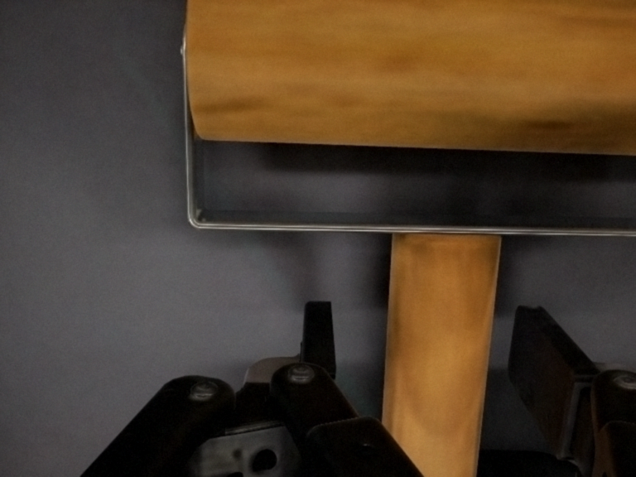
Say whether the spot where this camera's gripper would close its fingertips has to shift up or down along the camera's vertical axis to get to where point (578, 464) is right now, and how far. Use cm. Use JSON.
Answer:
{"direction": "down", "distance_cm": 2.2}

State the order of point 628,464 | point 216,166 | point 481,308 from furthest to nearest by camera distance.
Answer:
point 216,166 → point 481,308 → point 628,464

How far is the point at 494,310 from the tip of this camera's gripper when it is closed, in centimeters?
2.6

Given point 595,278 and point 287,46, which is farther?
point 595,278

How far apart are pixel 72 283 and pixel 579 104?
13.8 centimetres

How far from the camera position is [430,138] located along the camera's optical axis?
5.34 inches

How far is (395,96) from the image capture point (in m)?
0.126

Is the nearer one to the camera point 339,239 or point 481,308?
point 481,308

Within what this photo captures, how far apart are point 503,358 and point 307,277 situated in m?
0.064

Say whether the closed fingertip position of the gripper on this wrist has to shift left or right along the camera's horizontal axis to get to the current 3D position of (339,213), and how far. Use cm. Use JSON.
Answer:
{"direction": "left", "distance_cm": 2.2}

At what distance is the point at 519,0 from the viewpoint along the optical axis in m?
0.124

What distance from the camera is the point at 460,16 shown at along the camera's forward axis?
122mm

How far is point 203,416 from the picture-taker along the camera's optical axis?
10.6 cm

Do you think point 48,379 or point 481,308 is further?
point 48,379

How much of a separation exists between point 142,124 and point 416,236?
0.257 feet

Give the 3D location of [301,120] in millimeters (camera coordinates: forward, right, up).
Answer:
(130, -3, 25)

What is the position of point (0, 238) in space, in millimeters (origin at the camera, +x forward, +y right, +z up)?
(171, -88, 0)

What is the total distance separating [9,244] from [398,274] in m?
0.108

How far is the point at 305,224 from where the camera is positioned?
5.69 inches

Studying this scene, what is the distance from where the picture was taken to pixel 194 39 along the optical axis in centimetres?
12.1

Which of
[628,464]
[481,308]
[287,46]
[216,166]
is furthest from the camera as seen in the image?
[216,166]

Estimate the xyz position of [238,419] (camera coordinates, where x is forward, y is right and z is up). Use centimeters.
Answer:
(11.5, -1.5, -3.4)

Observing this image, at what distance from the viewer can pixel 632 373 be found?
12.3 centimetres

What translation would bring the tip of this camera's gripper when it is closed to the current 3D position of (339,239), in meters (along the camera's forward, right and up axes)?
(0.004, -0.022, 0.024)

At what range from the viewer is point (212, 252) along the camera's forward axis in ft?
0.571

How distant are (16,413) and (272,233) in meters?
0.096

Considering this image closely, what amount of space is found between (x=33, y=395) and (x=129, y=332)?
36 millimetres
